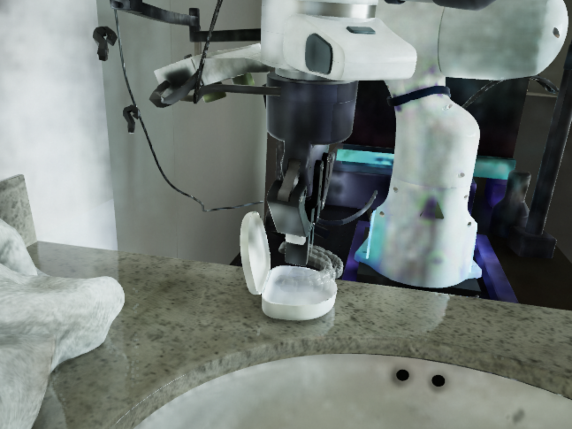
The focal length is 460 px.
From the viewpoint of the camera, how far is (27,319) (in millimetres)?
287

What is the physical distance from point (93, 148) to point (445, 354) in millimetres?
528

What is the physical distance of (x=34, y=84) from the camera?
52.7 cm

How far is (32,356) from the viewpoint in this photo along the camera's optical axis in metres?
0.280

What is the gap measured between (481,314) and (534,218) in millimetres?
512

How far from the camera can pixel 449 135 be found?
58.0 cm

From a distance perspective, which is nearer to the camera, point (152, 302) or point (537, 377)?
point (537, 377)

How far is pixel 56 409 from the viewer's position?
11.71 inches

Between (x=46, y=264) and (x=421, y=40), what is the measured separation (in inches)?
19.87

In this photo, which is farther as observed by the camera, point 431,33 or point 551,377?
point 431,33

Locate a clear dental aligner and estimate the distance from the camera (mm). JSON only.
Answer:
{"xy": [314, 277], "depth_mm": 397}

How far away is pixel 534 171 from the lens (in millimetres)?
1831

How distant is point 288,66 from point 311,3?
45mm

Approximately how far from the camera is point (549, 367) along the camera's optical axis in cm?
36.5

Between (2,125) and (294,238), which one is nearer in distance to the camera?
(294,238)

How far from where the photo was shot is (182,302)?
1.416 ft

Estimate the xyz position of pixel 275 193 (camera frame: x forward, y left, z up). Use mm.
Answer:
(360, 8, 17)

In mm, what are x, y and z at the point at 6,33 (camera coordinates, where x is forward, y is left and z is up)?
(483, 289, 188)
